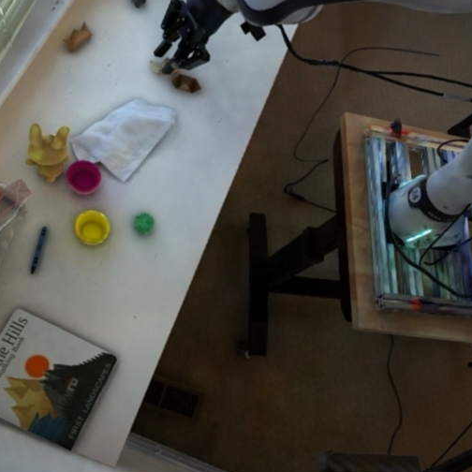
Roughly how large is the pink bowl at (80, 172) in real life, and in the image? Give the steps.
True span ≈ 6.0 cm
Opposite edges: (66, 177), (101, 177)
Span in pixels = 101 − 66 = 35 px
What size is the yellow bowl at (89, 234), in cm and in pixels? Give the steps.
True span ≈ 6.0 cm
Opposite edges: (79, 214), (104, 239)
Span in pixels = √((104 − 79)² + (239 − 214)²) = 35 px
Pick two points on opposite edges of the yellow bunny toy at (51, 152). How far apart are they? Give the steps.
True span ≈ 7.3 cm
Opposite edges: (27, 150), (69, 154)
Span in pixels = √((69 − 27)² + (154 − 150)²) = 42 px
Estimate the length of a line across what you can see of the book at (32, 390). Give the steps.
True span ≈ 15.7 cm
Opposite edges: (16, 425), (63, 330)
Span in pixels = √((63 − 16)² + (425 − 330)²) = 106 px
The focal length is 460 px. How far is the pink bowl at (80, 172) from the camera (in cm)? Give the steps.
Distance = focal length × true span / span in pixels = 460 × 6.0 / 35 = 78.9 cm
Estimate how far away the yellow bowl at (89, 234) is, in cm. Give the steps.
Distance = focal length × true span / span in pixels = 460 × 6.0 / 35 = 78.9 cm
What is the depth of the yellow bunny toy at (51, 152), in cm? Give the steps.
Distance = focal length × true span / span in pixels = 460 × 7.3 / 42 = 80.0 cm
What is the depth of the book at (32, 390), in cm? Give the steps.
Distance = focal length × true span / span in pixels = 460 × 15.7 / 106 = 68.1 cm
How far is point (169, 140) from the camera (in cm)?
89.9
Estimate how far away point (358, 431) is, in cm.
200.0
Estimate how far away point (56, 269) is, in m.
0.782
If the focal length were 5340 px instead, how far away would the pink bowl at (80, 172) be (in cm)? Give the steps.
Distance = focal length × true span / span in pixels = 5340 × 6.0 / 35 = 915.4 cm
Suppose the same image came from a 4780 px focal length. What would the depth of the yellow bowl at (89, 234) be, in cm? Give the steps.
Distance = focal length × true span / span in pixels = 4780 × 6.0 / 35 = 819.4 cm
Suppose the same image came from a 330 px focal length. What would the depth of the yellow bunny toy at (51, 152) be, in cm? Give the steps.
Distance = focal length × true span / span in pixels = 330 × 7.3 / 42 = 57.4 cm
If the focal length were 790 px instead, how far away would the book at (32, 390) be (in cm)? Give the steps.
Distance = focal length × true span / span in pixels = 790 × 15.7 / 106 = 117.0 cm
